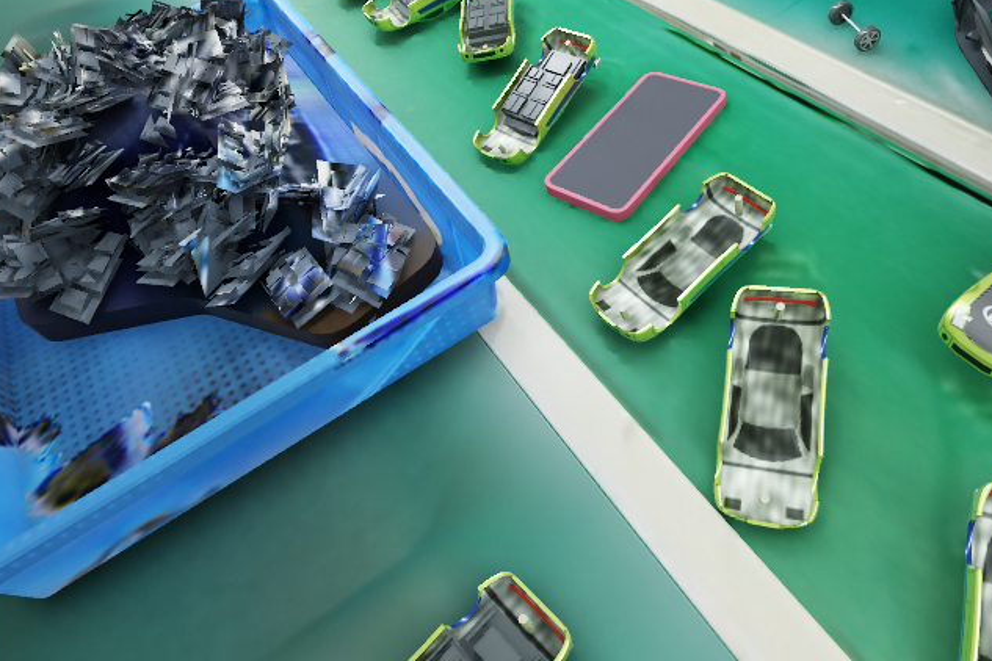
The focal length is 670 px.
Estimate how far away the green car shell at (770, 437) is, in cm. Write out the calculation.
True span: about 14.0 cm
Endpoints: (764, 526), (782, 288)
Span in pixels = sqrt((782 - 764)^2 + (526 - 288)^2) = 239 px
Distance from the camera = focal length * true span / span in pixels = 670 * 14.0 / 239 = 39.2 cm
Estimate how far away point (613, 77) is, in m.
0.642
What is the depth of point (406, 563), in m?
0.397
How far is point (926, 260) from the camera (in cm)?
45.3
